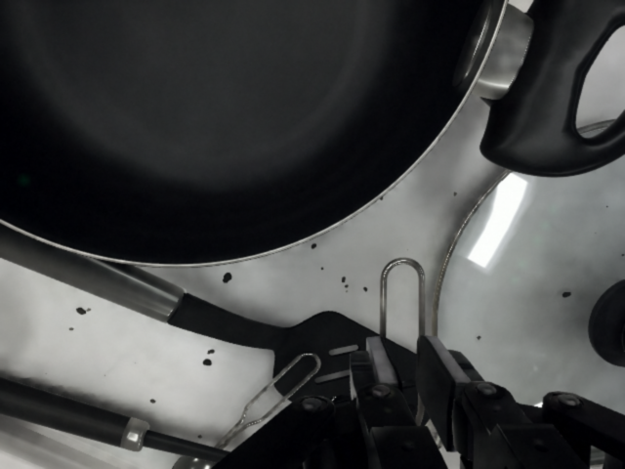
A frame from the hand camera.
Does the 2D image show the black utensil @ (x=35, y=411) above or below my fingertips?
Below.
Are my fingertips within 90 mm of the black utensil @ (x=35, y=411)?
No.
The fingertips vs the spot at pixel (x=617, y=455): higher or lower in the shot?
Higher.
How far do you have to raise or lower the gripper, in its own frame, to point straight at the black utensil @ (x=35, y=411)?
75 mm down.
